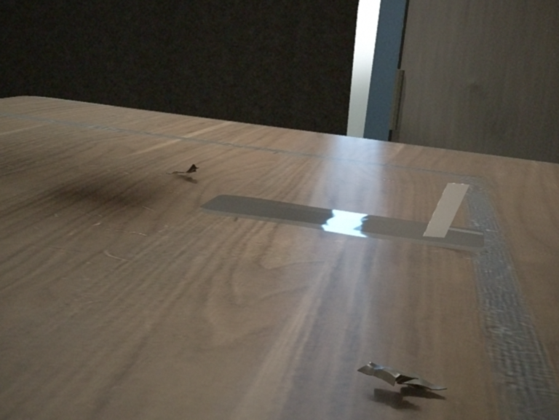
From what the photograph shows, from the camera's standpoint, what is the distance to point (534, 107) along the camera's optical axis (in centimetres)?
236.2

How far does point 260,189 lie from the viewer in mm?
754

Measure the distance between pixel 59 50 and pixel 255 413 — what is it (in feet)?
7.136

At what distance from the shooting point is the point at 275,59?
2.355 metres

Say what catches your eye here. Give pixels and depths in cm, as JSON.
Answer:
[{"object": "clear film strip", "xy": [421, 232], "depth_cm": 64.2}]

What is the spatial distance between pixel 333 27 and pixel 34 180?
67.15 inches

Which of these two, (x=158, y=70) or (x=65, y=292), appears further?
(x=158, y=70)

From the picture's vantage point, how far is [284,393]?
0.346m

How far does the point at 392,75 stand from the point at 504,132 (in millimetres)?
251

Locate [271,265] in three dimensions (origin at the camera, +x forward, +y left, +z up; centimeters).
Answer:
(52.6, 0.3, -2.4)

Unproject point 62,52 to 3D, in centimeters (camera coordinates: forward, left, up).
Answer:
(242.1, 44.2, 32.0)

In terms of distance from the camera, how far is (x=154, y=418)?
0.312m

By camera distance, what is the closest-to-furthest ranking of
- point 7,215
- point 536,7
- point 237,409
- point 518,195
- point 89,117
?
point 237,409 → point 7,215 → point 518,195 → point 89,117 → point 536,7

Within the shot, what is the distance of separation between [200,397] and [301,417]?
29 mm

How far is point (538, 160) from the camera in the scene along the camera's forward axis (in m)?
2.375

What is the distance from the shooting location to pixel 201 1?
2368 millimetres

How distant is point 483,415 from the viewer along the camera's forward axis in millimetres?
347

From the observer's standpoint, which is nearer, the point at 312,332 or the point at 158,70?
the point at 312,332
